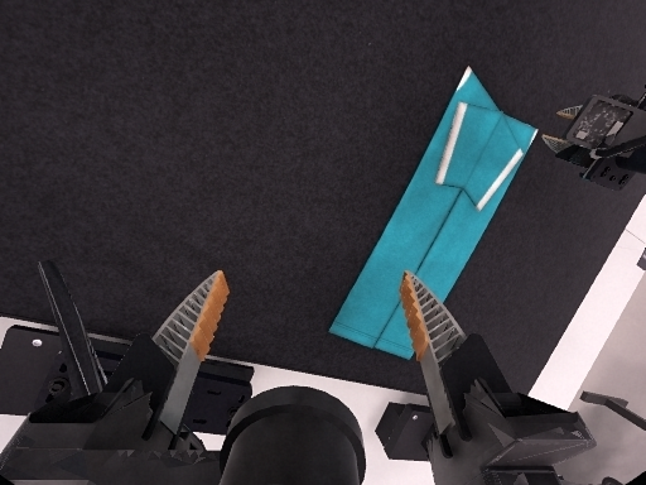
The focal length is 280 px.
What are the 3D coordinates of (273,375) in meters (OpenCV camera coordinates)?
(-0.077, 0.206, 0.434)

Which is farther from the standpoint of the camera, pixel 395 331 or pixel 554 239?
pixel 554 239

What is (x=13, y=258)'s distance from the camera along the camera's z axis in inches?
11.08

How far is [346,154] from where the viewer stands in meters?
0.361

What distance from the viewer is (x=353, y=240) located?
1.294ft

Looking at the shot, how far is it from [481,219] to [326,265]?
10.40 inches

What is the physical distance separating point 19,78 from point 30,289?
203 millimetres

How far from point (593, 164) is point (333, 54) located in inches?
12.59

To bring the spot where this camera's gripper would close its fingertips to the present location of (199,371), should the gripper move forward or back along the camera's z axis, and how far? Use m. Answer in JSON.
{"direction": "forward", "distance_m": 0.185}

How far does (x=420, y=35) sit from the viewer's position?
0.353 metres

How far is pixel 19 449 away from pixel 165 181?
289mm

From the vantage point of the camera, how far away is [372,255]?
40.3 centimetres

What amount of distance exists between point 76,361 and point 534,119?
2.065 ft

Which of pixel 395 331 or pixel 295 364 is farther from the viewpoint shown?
pixel 395 331

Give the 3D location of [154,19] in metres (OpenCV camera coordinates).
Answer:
(-0.162, -0.214, 0.270)

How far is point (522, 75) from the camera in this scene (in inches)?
16.28

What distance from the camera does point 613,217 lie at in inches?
22.11

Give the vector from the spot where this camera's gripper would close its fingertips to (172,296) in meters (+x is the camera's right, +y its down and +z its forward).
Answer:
(-0.177, 0.042, 0.198)

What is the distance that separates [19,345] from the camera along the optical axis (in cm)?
28.4

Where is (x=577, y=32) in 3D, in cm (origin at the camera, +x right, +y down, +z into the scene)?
(38.5, -31.8, 42.5)

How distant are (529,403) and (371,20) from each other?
0.396m

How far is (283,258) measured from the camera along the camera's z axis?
36.9 centimetres

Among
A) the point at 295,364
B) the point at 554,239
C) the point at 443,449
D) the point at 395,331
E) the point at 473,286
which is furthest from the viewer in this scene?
the point at 554,239

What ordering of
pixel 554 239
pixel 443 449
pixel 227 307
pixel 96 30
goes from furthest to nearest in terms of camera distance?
pixel 554 239, pixel 227 307, pixel 96 30, pixel 443 449

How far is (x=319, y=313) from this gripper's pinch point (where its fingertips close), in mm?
279

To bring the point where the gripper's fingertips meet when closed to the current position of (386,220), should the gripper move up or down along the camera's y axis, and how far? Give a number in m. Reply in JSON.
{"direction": "up", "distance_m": 0.055}
